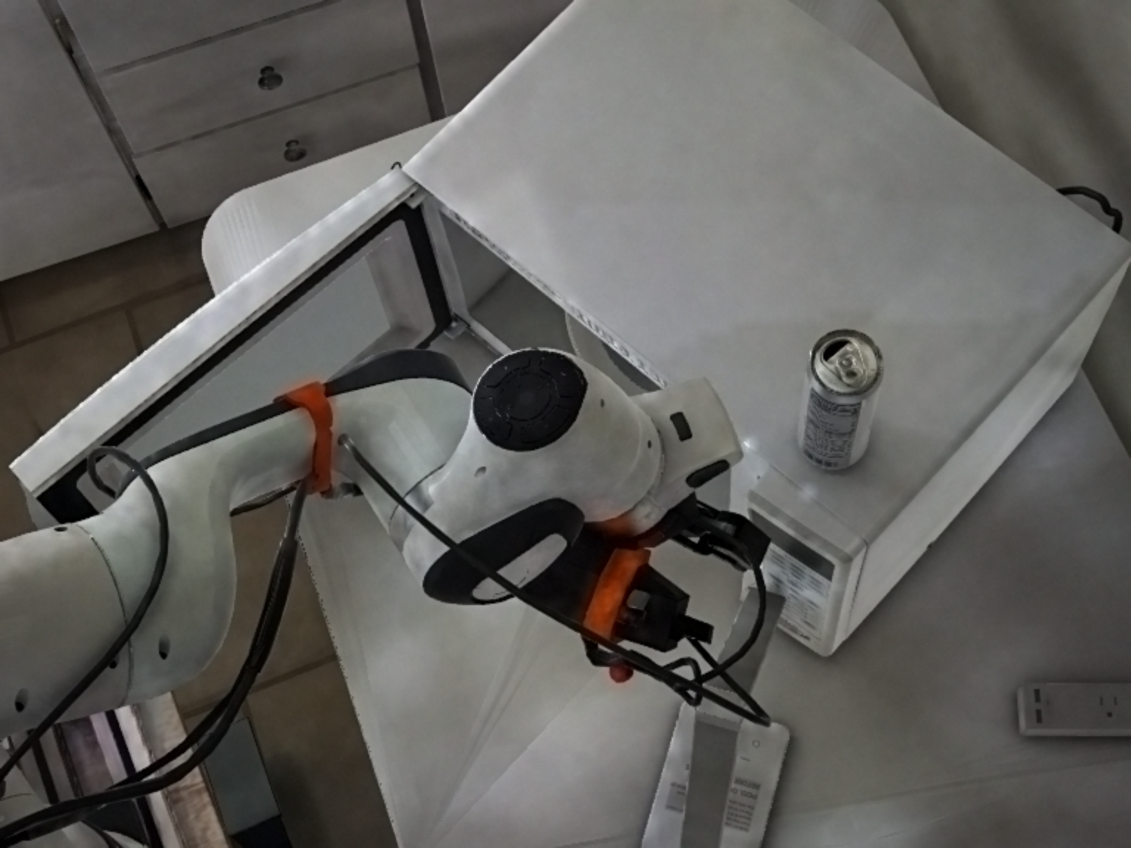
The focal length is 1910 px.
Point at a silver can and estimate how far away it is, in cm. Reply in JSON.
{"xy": [844, 440], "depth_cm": 147.8}
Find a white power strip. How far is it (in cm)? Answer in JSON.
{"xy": [1102, 714], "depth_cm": 173.4}
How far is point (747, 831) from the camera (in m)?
1.728
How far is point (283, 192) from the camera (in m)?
2.028
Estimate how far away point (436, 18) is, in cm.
253.7
